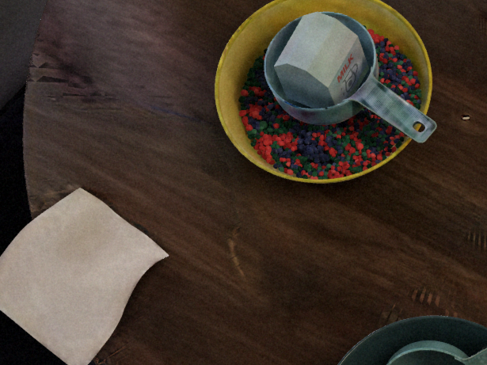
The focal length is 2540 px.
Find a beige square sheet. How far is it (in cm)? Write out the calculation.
Pixel: (74, 262)
Edge pixels: (27, 332), (119, 215)
Size in the image = sqrt((119 - 27)**2 + (332 - 215)**2) = 149 px
True size ~ 12.1 cm
Distance = focal length * true size / size in the image = 2540 * 12.1 / 149 = 206.3 cm
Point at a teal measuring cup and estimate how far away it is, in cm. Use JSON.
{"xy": [425, 353], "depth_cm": 198.9}
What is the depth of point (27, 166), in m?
2.11
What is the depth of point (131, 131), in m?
2.12
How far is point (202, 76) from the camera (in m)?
2.13
